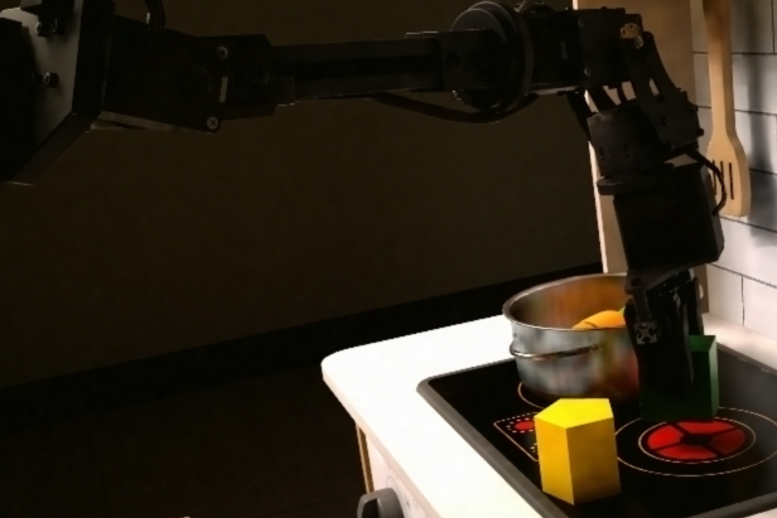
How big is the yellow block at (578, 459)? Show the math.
Real span: about 5.2 cm
Endpoints: (571, 399), (583, 502)
Span in the image = sqrt((583 - 571)^2 + (502 - 399)^2) = 104 px
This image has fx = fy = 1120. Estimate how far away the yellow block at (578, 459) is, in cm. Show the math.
Depth = focal length * real span / span in the image = 1120 * 5.2 / 104 = 56.0 cm
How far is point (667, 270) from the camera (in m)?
0.540
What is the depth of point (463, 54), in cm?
47.0
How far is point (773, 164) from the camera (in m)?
0.704
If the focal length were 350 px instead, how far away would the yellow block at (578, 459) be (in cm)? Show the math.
Depth = focal length * real span / span in the image = 350 * 5.2 / 104 = 17.5 cm
